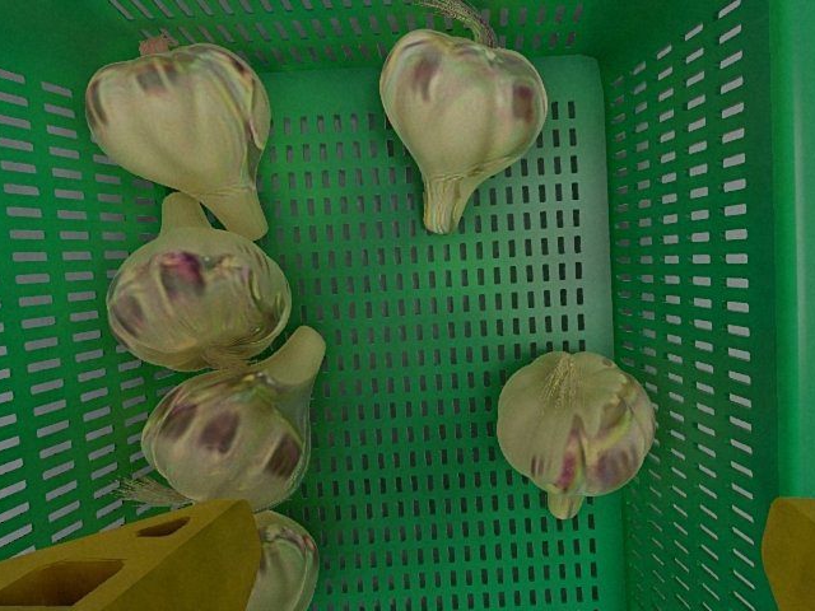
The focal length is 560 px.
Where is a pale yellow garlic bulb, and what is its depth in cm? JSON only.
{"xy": [494, 122], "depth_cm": 19.7}
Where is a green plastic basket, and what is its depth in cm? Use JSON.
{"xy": [767, 38], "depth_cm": 15.3}
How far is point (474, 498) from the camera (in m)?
0.264
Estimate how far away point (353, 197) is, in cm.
25.2
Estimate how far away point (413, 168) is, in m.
0.251
